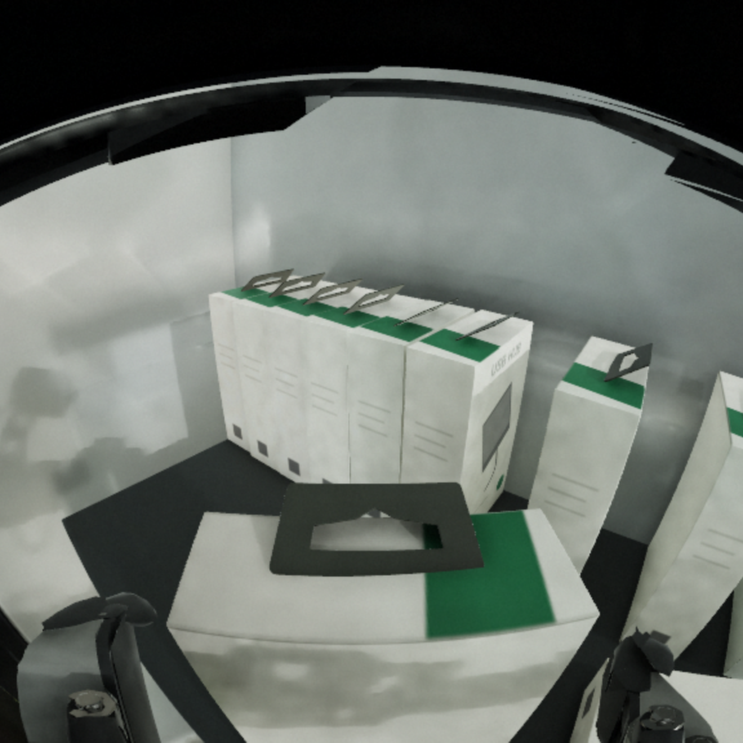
Q: left/right + up/down from the gripper's centerline to pixel (499,468)
Use cm. Roughly is fine.
A: right 10; up 3
Q: Does aligning the hand with pixel (689,568) involve moving right?
A: Yes
Q: Fingertips to pixel (226,357): how far, in cm? Roughly is fine. Number only.
A: 33
